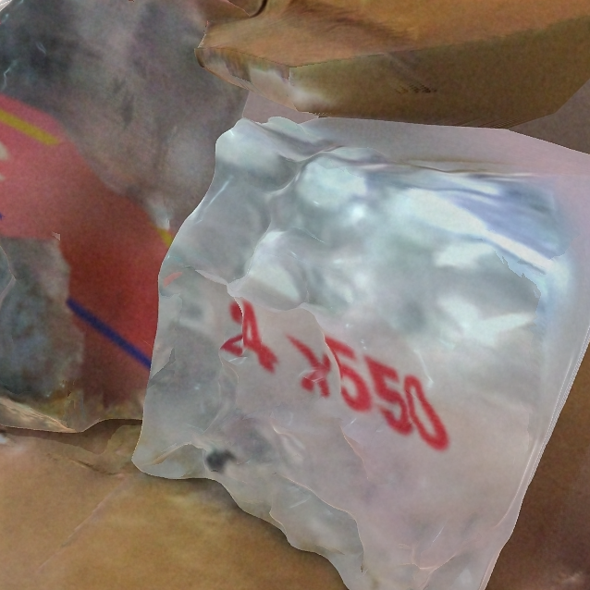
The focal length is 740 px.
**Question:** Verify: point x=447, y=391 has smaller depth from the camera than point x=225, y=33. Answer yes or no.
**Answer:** yes

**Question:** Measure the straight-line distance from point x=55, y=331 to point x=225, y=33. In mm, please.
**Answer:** 214 mm

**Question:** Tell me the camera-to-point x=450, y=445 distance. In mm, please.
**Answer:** 379 mm

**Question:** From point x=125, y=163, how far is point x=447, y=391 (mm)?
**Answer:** 229 mm

